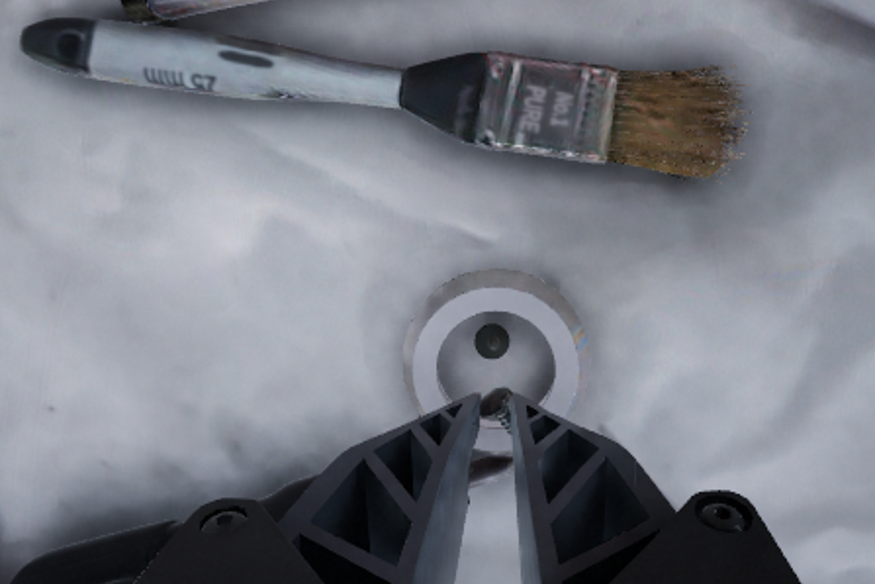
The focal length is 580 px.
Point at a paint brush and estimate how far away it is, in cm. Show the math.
Pixel: (564, 116)
Edge pixels: (66, 73), (732, 123)
Span in the image = √((732 − 66)² + (123 − 73)²) = 668 px
Physical span ≈ 16.7 cm
Distance from the camera = focal length × physical span / span in the image = 580 × 16.7 / 668 = 14.5 cm
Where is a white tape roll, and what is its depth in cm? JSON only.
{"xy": [525, 300], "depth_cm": 14.5}
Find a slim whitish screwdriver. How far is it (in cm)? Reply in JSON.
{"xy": [147, 0], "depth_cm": 14.1}
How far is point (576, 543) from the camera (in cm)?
7.9
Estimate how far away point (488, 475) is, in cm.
14.6
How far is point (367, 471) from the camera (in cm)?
8.4
